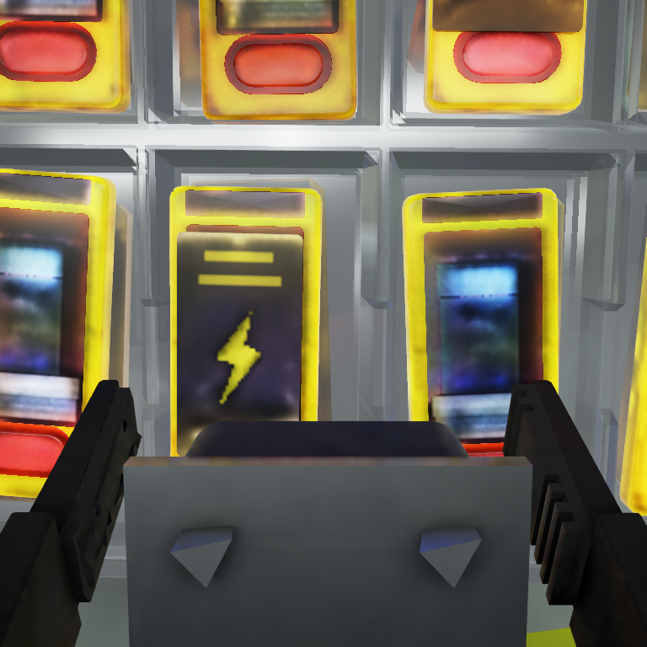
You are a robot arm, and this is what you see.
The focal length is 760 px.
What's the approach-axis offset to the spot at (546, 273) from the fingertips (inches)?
5.7

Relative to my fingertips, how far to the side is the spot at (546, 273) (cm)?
right 8.5

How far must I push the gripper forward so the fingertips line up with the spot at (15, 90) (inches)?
6.9

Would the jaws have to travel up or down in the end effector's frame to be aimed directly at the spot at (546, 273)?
down

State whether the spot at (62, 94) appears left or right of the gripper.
left

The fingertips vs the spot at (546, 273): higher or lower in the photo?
lower

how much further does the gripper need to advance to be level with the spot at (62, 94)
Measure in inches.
6.8

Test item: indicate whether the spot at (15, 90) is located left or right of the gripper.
left

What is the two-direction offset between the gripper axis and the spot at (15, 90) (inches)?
left 4.5, up 0.6

